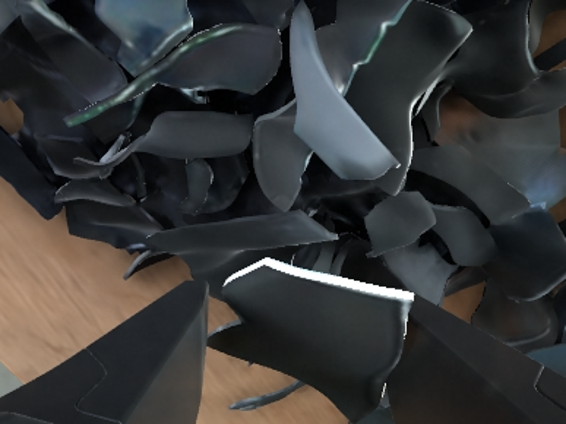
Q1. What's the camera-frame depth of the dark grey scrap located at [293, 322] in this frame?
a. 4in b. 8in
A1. a

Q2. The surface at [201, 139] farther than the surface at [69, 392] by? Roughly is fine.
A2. 3in

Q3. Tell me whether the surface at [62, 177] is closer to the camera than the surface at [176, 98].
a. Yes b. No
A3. b

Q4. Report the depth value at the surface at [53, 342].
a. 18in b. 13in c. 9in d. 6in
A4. c

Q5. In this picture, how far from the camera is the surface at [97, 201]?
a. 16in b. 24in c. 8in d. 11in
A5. c

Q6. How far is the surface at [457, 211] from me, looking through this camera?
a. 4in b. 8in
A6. b

